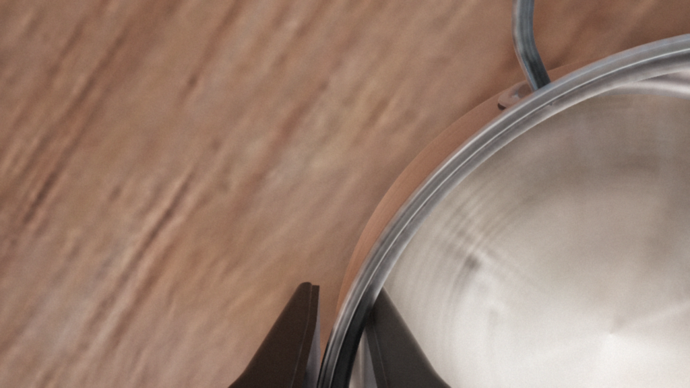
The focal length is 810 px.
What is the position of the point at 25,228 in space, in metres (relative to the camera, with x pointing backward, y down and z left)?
(-0.155, 0.007, 0.061)

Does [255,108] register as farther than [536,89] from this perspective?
Yes

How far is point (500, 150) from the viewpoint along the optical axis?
4.75 inches

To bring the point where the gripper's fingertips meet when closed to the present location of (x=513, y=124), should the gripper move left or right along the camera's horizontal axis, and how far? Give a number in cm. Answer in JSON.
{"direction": "right", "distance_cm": 1.8}

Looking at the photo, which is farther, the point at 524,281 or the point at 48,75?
the point at 48,75

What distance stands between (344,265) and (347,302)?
0.062 m

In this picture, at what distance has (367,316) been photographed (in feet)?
0.322

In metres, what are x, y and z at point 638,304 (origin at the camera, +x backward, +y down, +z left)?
(-0.129, 0.018, -0.047)

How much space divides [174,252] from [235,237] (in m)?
0.012

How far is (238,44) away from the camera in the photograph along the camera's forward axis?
0.475 feet

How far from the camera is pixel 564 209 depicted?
0.124m

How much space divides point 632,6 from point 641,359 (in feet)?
0.196

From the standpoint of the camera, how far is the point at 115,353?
0.526 feet

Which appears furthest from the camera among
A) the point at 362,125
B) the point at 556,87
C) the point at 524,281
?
the point at 362,125

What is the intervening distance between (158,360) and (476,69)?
8.3 cm

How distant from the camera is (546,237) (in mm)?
125

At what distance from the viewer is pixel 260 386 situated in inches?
3.27

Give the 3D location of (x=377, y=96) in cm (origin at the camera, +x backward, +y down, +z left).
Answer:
(-14.6, -1.7, -0.6)

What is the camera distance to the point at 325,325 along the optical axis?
0.157 meters

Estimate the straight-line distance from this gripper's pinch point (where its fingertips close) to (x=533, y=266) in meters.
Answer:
0.032

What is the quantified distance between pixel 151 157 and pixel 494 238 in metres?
0.066

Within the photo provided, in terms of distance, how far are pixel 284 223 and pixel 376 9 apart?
0.042 m

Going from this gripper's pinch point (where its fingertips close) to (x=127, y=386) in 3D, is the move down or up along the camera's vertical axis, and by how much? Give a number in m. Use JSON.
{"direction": "down", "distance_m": 0.020}

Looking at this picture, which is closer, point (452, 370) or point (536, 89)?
point (536, 89)

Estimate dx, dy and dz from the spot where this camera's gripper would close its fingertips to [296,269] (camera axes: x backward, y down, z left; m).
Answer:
(-0.040, -0.004, 0.009)

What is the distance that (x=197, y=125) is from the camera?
0.488 feet

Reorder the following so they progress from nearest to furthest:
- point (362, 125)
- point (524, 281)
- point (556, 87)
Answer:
point (556, 87)
point (524, 281)
point (362, 125)
